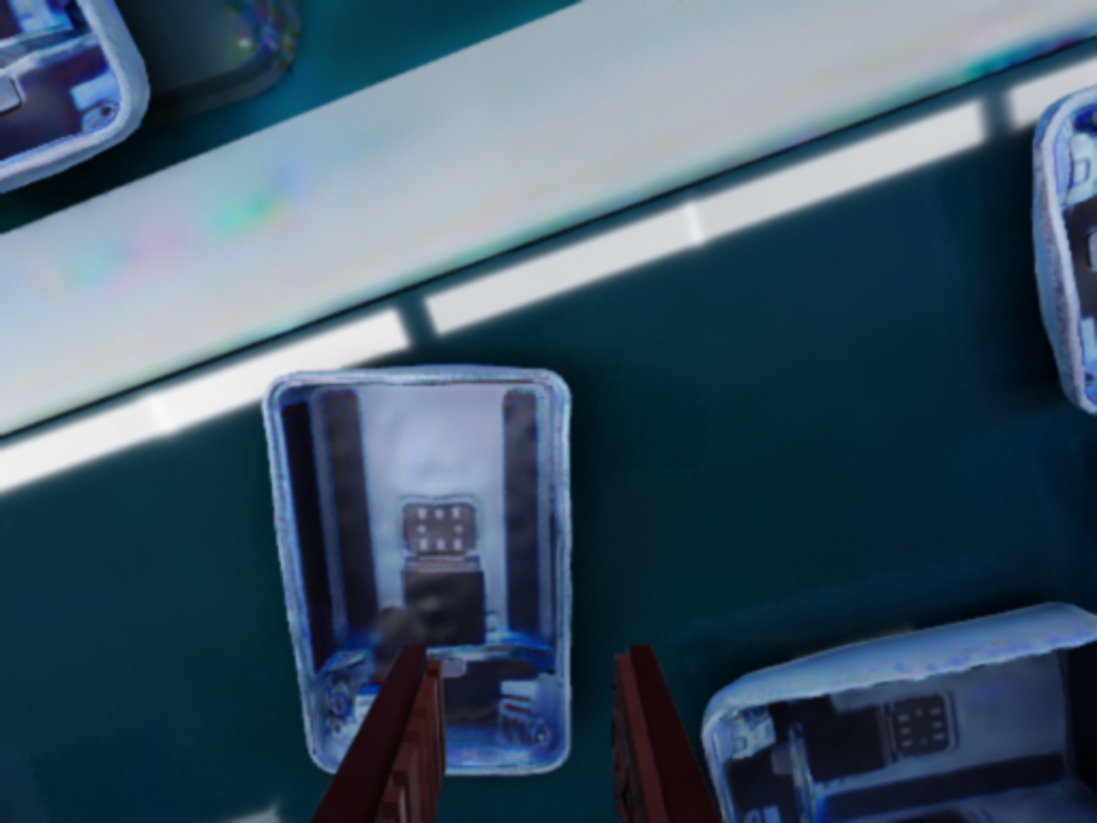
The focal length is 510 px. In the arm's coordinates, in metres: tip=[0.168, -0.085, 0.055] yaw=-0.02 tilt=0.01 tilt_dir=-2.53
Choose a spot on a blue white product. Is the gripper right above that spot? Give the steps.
Blue white product: pixel (412, 489)
Where the gripper would land: (535, 570)
Offset right in the image ~ -0.030 m
Offset up in the image ~ 0.021 m
Image right, in the arm's axes = (cos(yaw), sin(yaw)) = (cos(-0.02), sin(-0.02)) = (1.000, -0.020)
Image up, in the arm's axes = (-sin(yaw), cos(yaw)) = (0.020, 1.000)
Move = offset right * image right + offset up * image up = -0.030 * (1.000, -0.020) + 0.021 * (0.020, 1.000) = (-0.030, 0.022) m
Target = tip + move = (0.168, -0.085) + (-0.030, 0.022) = (0.138, -0.063) m
Length of the move = sqrt((-0.030)**2 + 0.022**2) = 0.037 m
Lined up (within 0.02 m)? 0.037 >= 0.02, so no
